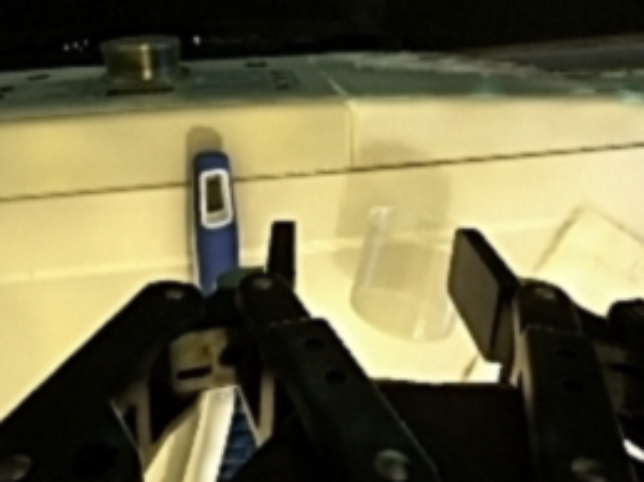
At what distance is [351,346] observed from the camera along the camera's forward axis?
1.222ft

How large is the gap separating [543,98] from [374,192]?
0.120 m

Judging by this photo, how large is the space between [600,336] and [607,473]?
54 millimetres

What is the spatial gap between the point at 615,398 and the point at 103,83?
1.089 ft

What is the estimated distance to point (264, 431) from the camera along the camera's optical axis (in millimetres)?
109

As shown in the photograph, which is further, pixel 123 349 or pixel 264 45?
pixel 264 45

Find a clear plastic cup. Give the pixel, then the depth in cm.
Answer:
(389, 259), 29.7 cm

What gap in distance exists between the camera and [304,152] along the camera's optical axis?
1.053ft

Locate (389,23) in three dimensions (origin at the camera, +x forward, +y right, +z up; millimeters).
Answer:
(1291, 159, 525)

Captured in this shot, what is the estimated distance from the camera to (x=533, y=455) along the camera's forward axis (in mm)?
83

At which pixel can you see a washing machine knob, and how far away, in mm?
(140, 63), 337 mm

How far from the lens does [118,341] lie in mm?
99

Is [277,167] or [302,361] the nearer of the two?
[302,361]

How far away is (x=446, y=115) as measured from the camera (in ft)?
1.087

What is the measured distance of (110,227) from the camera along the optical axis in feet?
1.026

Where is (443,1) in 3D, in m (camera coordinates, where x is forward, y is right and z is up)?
(1.299, 0.292, 0.582)

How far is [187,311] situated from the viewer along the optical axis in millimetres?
111

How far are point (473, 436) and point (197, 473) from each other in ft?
0.942
